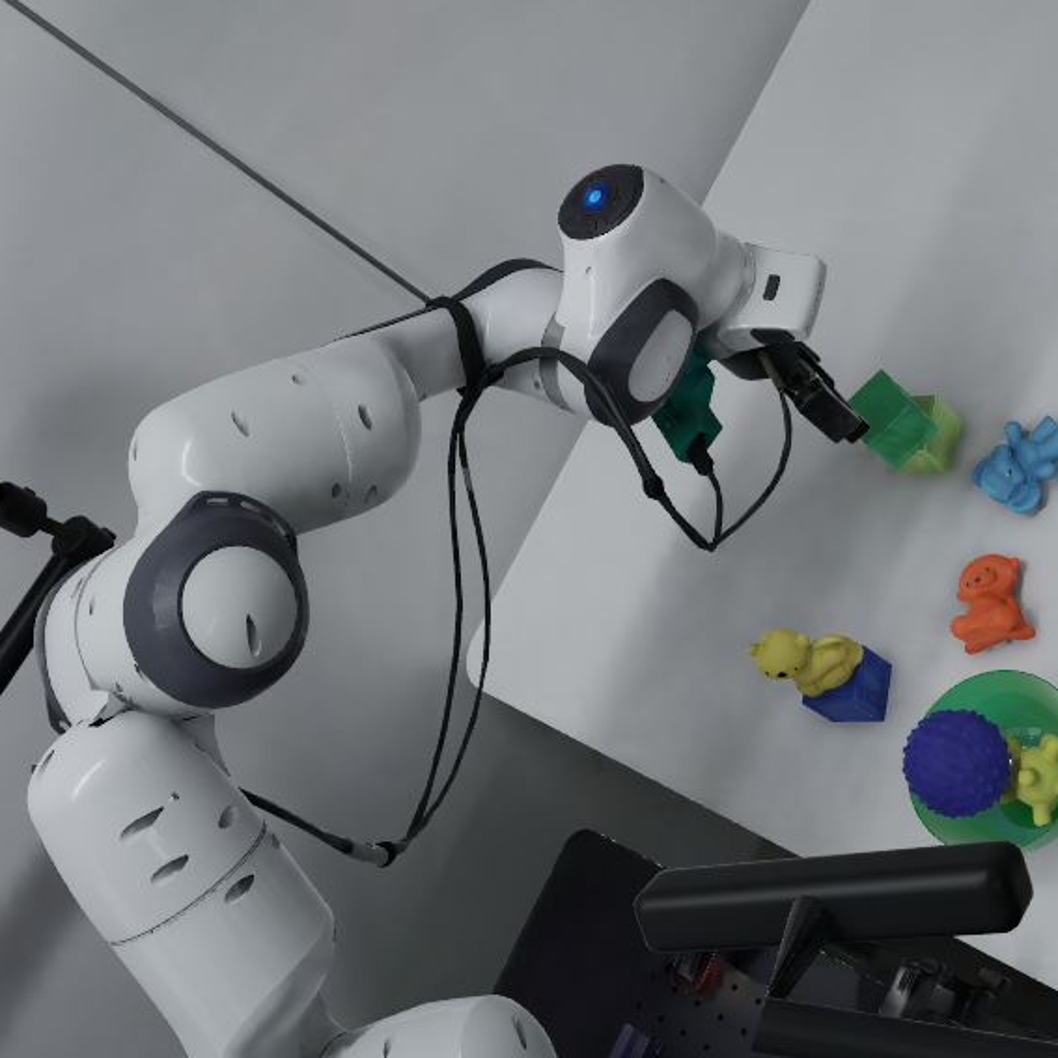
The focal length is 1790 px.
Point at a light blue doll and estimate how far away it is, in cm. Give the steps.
Location: (1017, 486)
Edges: (994, 500), (1053, 421)
Apparent span = √((1053 − 994)² + (500 − 421)²) = 99 px
Actual span ≈ 8.6 cm
Distance = focal length × actual span ÷ apparent span = 1790 × 8.6 ÷ 99 = 155.5 cm
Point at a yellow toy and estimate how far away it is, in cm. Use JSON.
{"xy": [807, 665], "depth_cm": 152.6}
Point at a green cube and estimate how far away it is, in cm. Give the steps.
Location: (892, 437)
Edges: (859, 390), (916, 450)
Apparent span = √((916 − 859)² + (450 − 390)²) = 83 px
Actual span ≈ 7.4 cm
Distance = focal length × actual span ÷ apparent span = 1790 × 7.4 ÷ 83 = 159.6 cm
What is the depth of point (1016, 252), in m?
1.695
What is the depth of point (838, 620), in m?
1.645
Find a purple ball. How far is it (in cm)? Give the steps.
Location: (971, 769)
Edges: (956, 710), (956, 817)
Apparent span = 817 − 710 = 107 px
Actual span ≈ 8.2 cm
Distance = focal length × actual span ÷ apparent span = 1790 × 8.2 ÷ 107 = 137.2 cm
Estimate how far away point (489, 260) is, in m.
1.793
